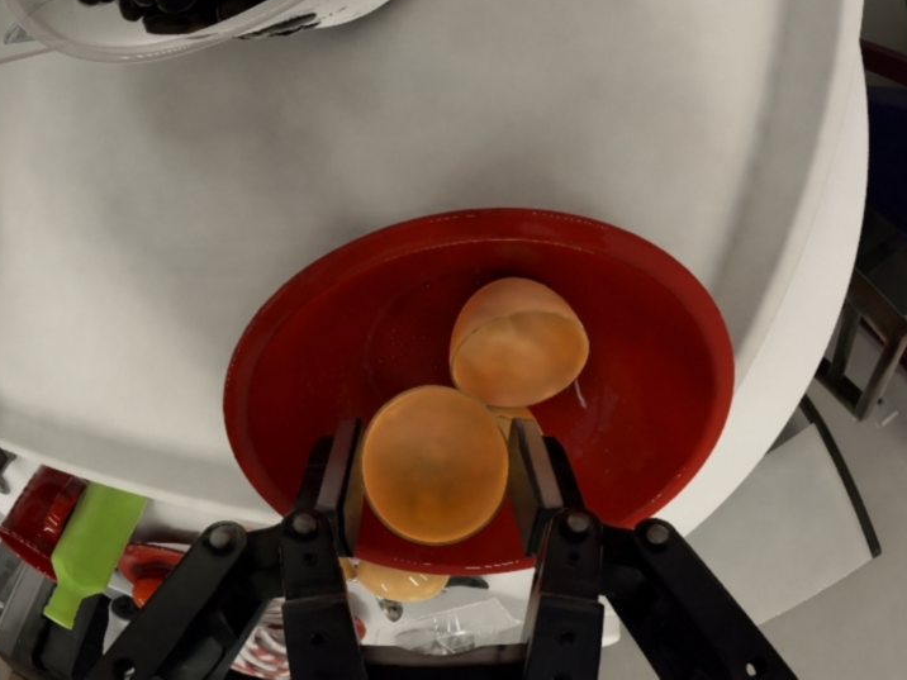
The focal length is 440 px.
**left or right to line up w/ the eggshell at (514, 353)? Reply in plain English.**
Looks like right.

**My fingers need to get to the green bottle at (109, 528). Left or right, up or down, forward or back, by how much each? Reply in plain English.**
To get to the green bottle: 0.217 meters left, 0.130 meters down and 0.028 meters forward.

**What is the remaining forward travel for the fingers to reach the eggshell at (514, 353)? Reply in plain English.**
0.033 meters.

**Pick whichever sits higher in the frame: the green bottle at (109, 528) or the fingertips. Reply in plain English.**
In the frame, the fingertips appear higher than the green bottle at (109, 528).

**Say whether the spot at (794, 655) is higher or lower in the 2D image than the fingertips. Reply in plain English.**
In the 2D image, the spot at (794, 655) appears lower than the fingertips.

